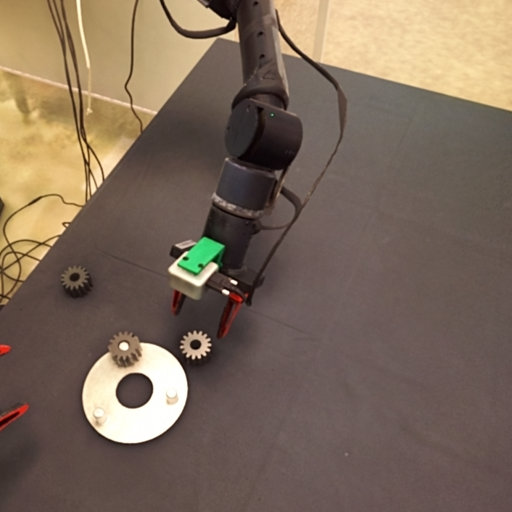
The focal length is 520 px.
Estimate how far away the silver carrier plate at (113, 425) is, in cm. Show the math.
Real span: about 13.7 cm
Opposite edges: (84, 410), (186, 380)
Span in pixels = sqrt((186 - 84)^2 + (410 - 380)^2) = 106 px
Distance = focal length * real span / span in pixels = 520 * 13.7 / 106 = 67.2 cm
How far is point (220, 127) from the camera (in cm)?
93.8
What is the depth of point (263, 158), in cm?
54.7
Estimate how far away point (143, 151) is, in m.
0.919
